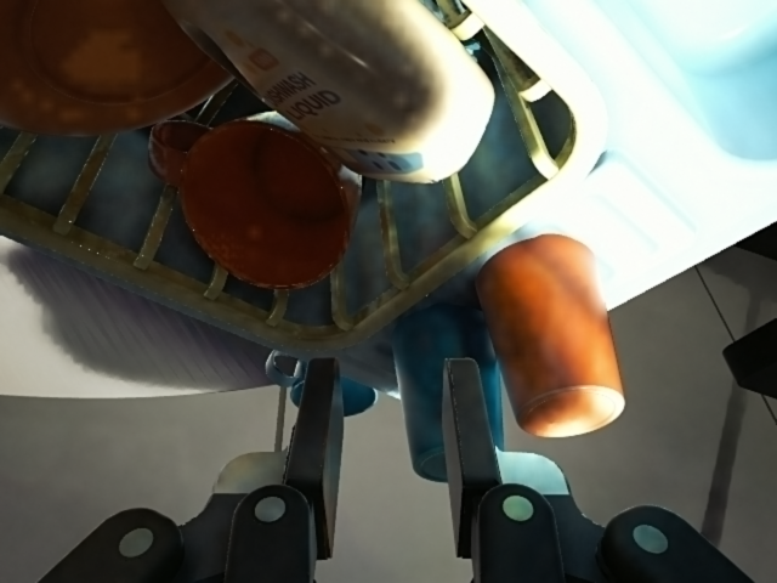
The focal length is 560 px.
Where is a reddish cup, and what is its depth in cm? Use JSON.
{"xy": [525, 311], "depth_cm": 16.8}
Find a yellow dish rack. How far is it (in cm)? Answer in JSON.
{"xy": [555, 64], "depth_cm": 13.3}
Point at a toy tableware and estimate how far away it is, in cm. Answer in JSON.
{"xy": [276, 237], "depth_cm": 21.6}
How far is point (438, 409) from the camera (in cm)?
18.4
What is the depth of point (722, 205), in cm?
17.7
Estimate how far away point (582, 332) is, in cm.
16.0
